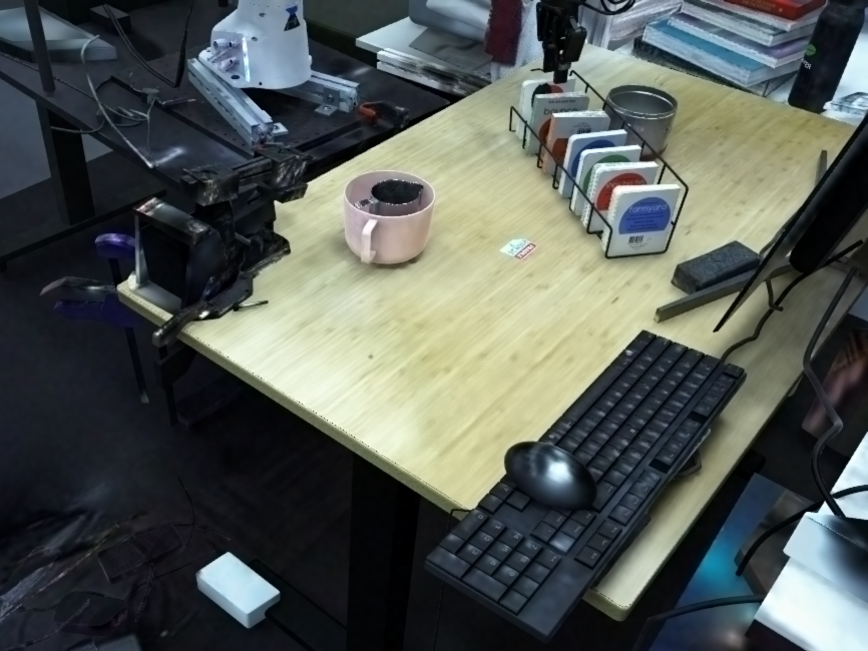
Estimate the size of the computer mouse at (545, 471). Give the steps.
Physical size ~ 9.3 cm
Edges: (506, 452), (596, 498)
Size in pixels = sqrt((596 - 506)**2 + (498 - 452)**2) = 101 px
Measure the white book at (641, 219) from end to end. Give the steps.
Physical size ~ 9.2 cm
Edges: (606, 221), (671, 219)
Size in pixels = sqrt((671 - 606)**2 + (221 - 219)**2) = 65 px
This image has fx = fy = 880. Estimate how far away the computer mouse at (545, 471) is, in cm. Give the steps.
Depth = focal length * physical size / size in pixels = 880 * 9.3 / 101 = 81.0 cm
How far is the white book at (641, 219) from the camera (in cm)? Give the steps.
Depth = focal length * physical size / size in pixels = 880 * 9.2 / 65 = 124.6 cm
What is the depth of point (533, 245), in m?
1.269
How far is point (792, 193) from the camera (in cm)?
139.9
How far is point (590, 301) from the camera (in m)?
1.173
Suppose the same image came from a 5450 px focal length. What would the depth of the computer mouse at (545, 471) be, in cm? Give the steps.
Depth = focal length * physical size / size in pixels = 5450 * 9.3 / 101 = 501.8 cm
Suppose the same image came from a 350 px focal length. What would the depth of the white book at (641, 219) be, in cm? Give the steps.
Depth = focal length * physical size / size in pixels = 350 * 9.2 / 65 = 49.5 cm
